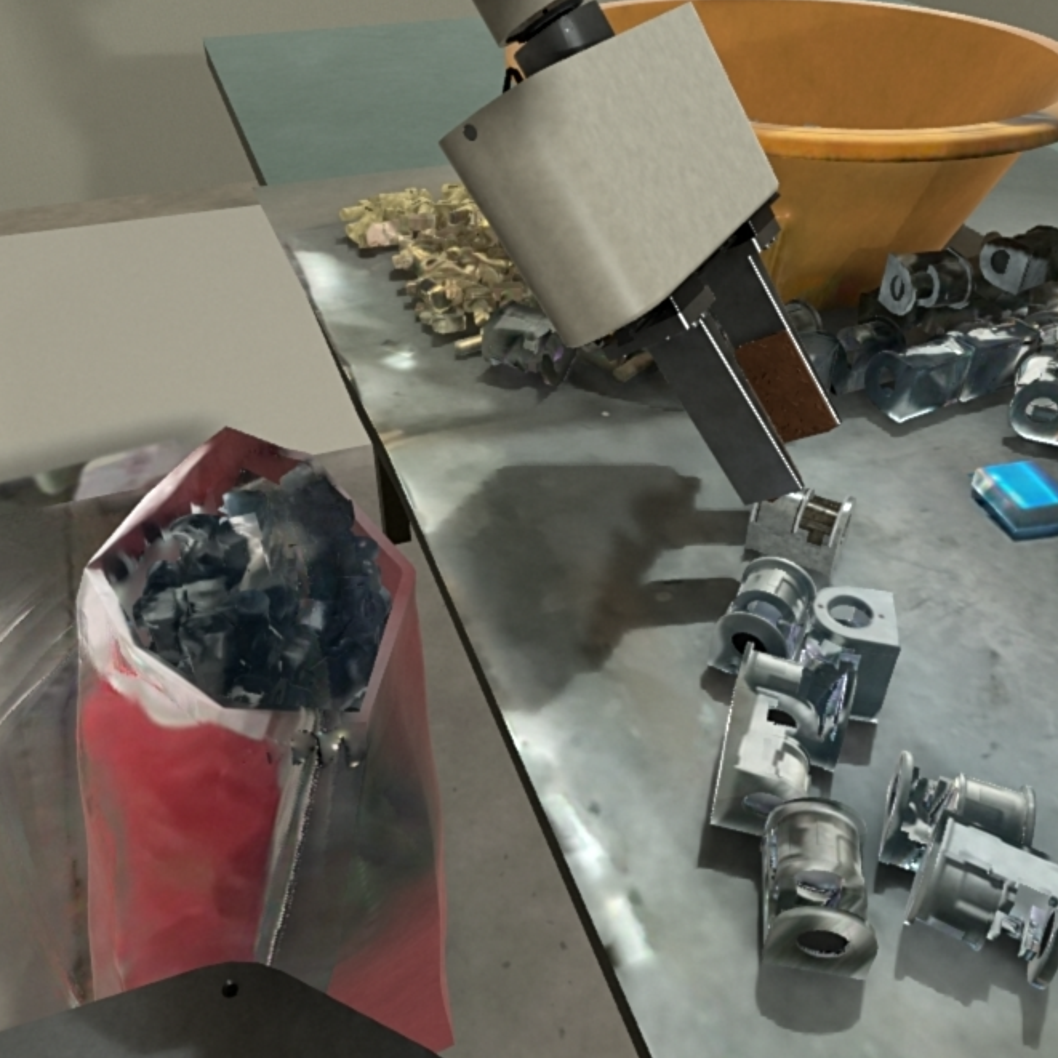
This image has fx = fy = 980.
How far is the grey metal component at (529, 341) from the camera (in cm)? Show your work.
Physical size ≈ 5.2 cm
Opposite edges: (485, 326), (575, 357)
Size in the image = sqrt((575 - 485)^2 + (357 - 326)^2) = 95 px
Distance = focal length * physical size / size in the image = 980 * 5.2 / 95 = 53.6 cm
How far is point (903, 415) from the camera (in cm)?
49.6
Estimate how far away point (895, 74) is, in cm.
71.0
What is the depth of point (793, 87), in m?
0.74
